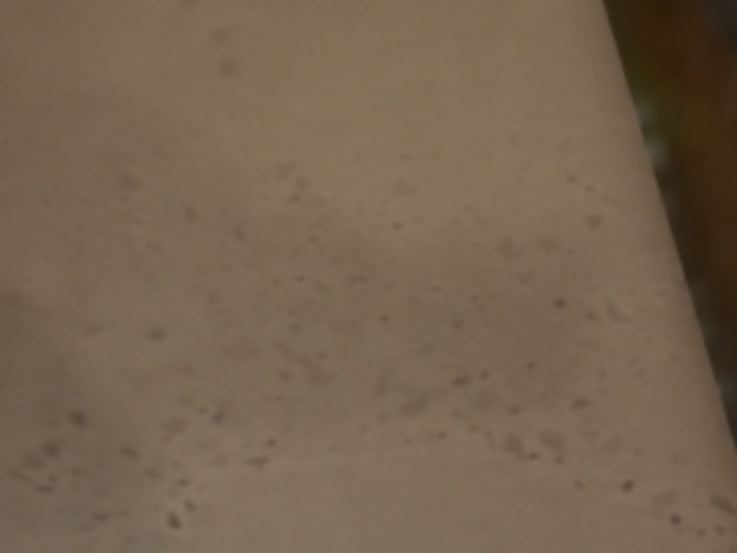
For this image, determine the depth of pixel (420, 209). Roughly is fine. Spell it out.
Twenty-five centimetres.
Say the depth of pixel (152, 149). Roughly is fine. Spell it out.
Twenty-five centimetres.
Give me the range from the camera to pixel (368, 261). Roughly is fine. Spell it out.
Twenty-six centimetres.
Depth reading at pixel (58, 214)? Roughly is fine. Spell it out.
Twenty-six centimetres.
